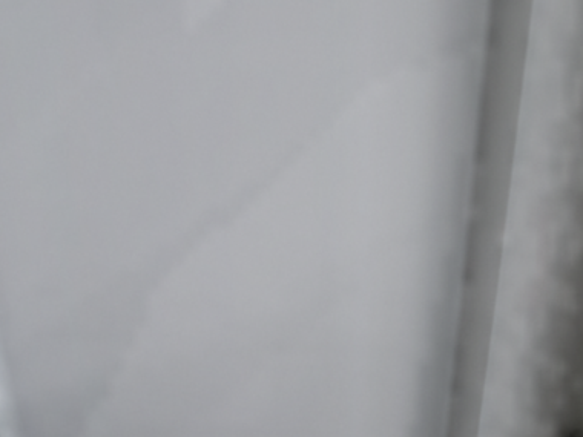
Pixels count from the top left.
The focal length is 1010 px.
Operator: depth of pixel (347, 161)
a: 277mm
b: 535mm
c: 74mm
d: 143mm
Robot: c
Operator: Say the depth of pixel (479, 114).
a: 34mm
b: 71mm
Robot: b
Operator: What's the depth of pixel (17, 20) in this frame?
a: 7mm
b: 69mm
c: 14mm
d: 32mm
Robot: b
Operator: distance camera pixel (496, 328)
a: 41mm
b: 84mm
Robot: b
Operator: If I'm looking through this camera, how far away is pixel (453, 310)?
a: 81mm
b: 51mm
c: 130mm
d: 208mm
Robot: a
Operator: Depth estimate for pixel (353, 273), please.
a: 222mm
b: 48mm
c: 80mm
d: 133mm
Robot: c
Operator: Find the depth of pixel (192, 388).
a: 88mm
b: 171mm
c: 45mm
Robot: a
